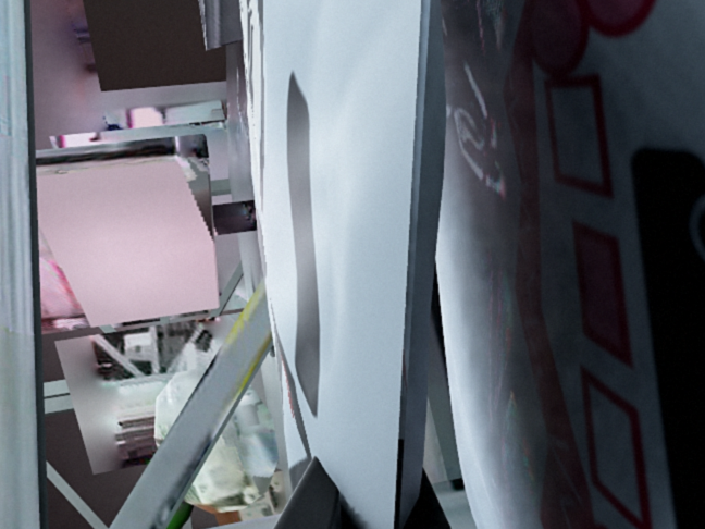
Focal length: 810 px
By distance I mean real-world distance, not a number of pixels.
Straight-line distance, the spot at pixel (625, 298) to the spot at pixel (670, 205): 2 centimeters.
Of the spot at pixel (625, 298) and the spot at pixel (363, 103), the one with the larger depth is the spot at pixel (625, 298).
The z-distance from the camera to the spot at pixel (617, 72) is 12 centimeters.
